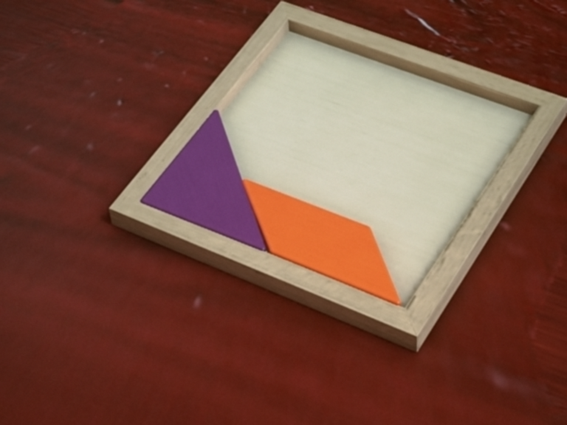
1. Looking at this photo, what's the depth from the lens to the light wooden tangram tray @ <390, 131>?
82.4 centimetres.
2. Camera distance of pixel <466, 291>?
76.3 centimetres.
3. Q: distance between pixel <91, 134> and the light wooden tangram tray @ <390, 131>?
14.6 centimetres.
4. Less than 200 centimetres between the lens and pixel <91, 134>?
Yes.
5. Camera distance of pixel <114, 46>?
88.2 centimetres.
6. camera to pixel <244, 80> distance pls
84.8 centimetres.
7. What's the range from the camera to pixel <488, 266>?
77.2 centimetres.
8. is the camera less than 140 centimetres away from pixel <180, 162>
Yes.
